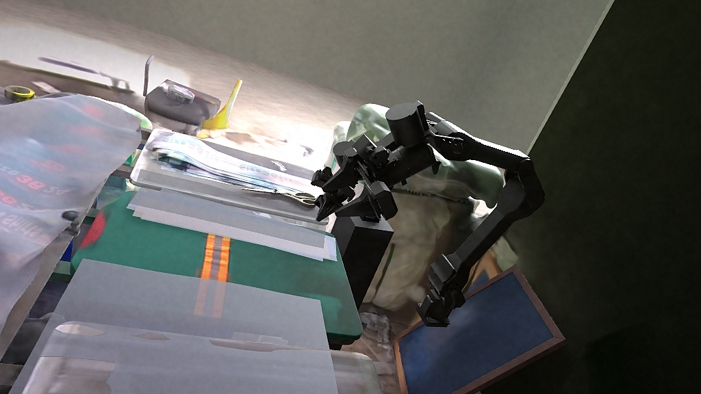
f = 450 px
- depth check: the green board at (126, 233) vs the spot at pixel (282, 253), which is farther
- the spot at pixel (282, 253)
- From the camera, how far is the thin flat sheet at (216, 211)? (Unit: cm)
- roughly 112.3 cm
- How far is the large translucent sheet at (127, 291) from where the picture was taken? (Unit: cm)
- roughly 83.2 cm
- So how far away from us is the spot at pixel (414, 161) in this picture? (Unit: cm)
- roughly 82.3 cm
